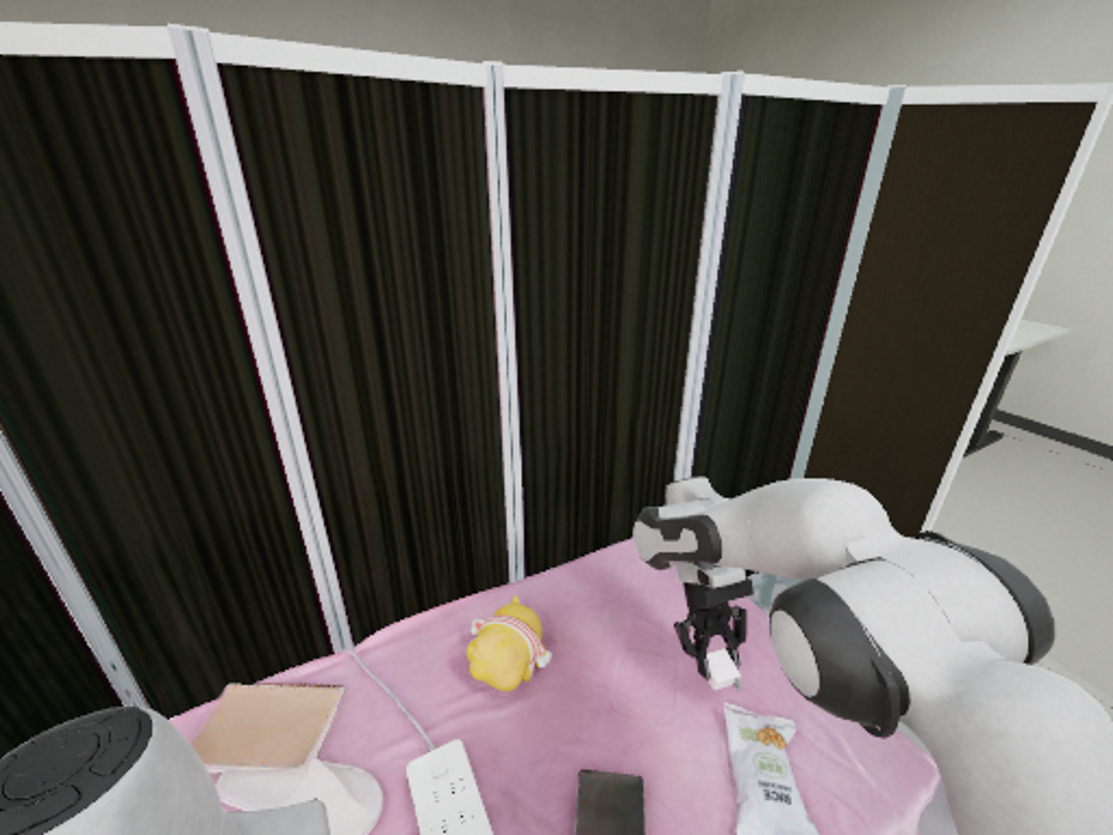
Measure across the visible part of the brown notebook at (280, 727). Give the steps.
Real size ≈ 22.4 cm
Opposite edges: (199, 727), (329, 727)
Size in the image = 329 - 199 = 130 px
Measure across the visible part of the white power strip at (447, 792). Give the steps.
Real size ≈ 9.3 cm
Opposite edges: (413, 804), (475, 783)
Size in the image = sqrt((475 - 413)^2 + (804 - 783)^2) = 65 px
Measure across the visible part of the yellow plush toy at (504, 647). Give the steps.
Real size ≈ 15.5 cm
Opposite edges: (469, 668), (540, 627)
Size in the image = sqrt((540 - 469)^2 + (668 - 627)^2) = 82 px
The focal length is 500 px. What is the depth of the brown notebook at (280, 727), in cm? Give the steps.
Depth = focal length * real size / size in the image = 500 * 22.4 / 130 = 86.2 cm
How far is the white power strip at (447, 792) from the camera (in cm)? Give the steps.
Depth = focal length * real size / size in the image = 500 * 9.3 / 65 = 71.5 cm
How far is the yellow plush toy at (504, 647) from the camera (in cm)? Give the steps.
Depth = focal length * real size / size in the image = 500 * 15.5 / 82 = 94.5 cm
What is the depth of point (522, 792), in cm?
78.0
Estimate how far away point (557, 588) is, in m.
1.159
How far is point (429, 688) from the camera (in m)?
0.936
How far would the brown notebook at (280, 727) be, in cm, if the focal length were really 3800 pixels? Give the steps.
Depth = focal length * real size / size in the image = 3800 * 22.4 / 130 = 654.8 cm
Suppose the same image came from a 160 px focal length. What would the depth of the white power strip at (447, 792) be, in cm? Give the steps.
Depth = focal length * real size / size in the image = 160 * 9.3 / 65 = 22.9 cm
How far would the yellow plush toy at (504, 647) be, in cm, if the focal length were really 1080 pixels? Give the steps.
Depth = focal length * real size / size in the image = 1080 * 15.5 / 82 = 204.1 cm
